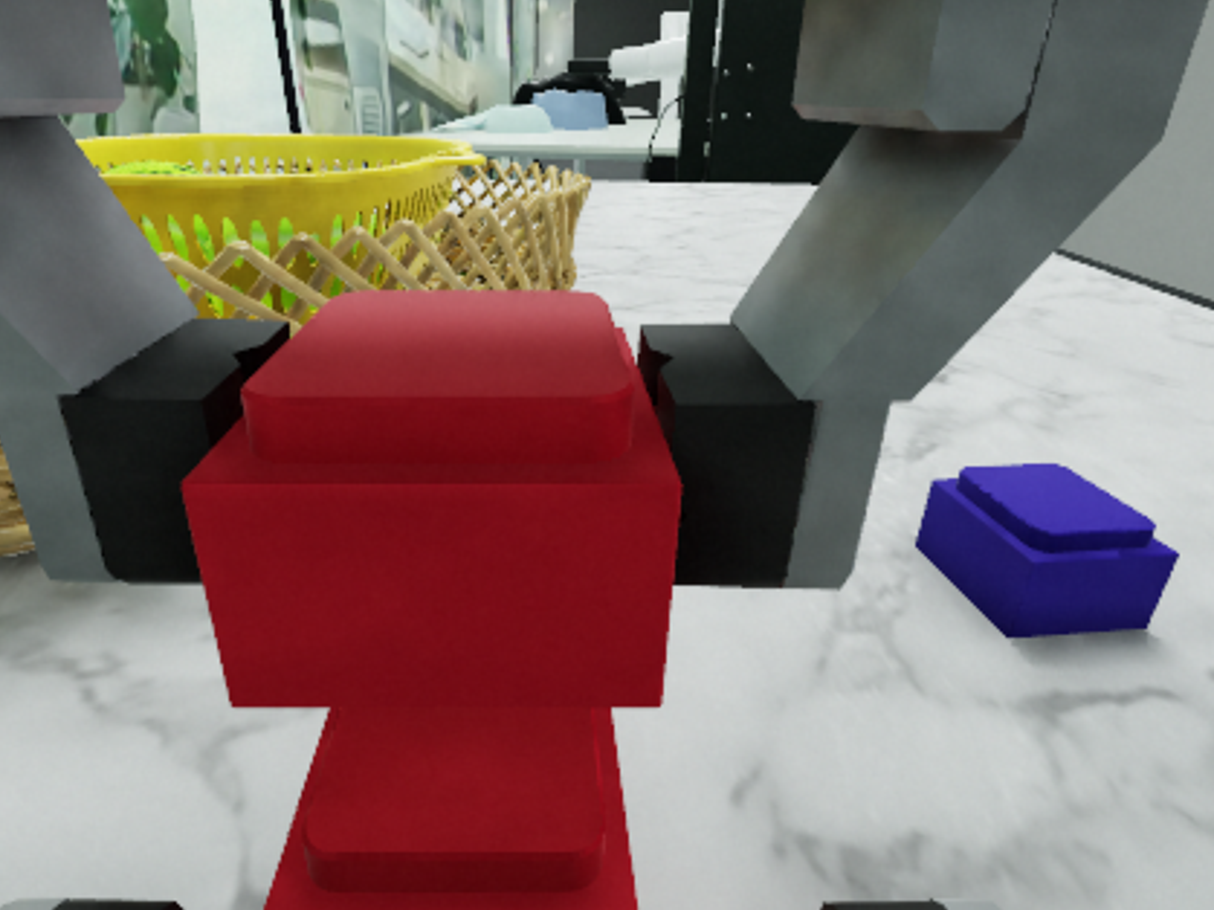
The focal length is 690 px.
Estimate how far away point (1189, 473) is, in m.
0.20
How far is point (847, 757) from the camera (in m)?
0.12
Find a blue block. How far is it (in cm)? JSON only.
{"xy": [1082, 563], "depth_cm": 13.5}
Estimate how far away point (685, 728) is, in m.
0.12
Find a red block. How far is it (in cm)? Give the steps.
Location: (412, 424)
Endpoints: (182, 498), (680, 498)
Size in the image = 680 - 182 = 498 px
Real size ≈ 3.1 cm
Depth = focal length × real size / size in the image = 690 × 3.1 / 498 = 4.3 cm
